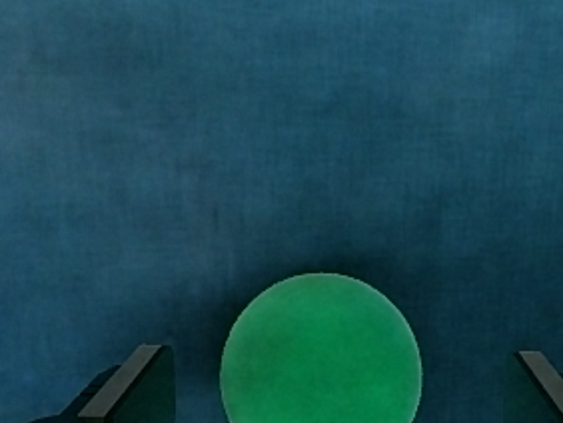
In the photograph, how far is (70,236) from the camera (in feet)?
0.55

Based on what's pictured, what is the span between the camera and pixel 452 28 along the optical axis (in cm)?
17.0

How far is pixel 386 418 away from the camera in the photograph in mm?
135

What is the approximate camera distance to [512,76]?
175 millimetres

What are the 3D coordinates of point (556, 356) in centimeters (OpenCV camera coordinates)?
(9.1, 4.8, 19.5)

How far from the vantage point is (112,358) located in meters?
0.17

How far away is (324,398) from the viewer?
0.13 metres

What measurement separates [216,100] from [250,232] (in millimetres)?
37

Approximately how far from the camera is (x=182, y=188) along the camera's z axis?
16.8cm

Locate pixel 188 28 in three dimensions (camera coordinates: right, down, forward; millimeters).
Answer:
(-24, -47, 160)

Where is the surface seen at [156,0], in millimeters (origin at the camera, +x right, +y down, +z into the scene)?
(-31, -54, 158)

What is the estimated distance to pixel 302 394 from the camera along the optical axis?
0.433 ft

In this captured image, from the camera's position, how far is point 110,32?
158mm

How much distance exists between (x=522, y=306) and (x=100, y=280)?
0.420ft
